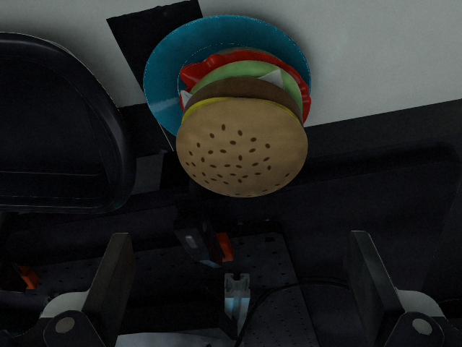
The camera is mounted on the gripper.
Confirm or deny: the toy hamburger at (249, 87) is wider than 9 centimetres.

no

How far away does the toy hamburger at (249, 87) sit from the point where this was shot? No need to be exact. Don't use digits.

seventeen centimetres

